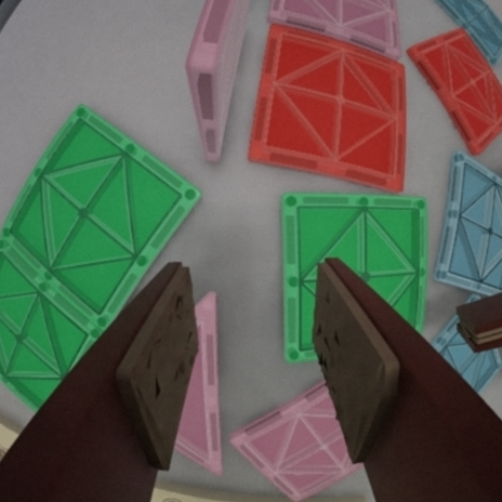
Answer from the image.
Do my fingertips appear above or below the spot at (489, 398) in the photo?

above

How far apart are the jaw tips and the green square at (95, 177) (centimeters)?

8.9 centimetres

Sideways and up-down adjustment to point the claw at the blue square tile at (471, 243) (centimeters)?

right 12.2 centimetres / up 0.1 centimetres

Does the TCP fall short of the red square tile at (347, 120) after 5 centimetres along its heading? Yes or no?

yes

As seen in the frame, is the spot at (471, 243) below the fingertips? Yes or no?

no

